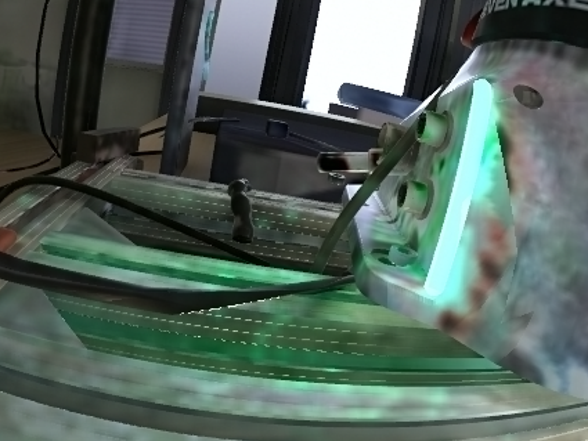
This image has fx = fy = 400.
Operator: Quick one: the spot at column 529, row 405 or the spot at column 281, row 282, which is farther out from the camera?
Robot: the spot at column 281, row 282
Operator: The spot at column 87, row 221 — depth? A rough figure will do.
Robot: 17 centimeters
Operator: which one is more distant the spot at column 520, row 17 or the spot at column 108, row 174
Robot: the spot at column 108, row 174
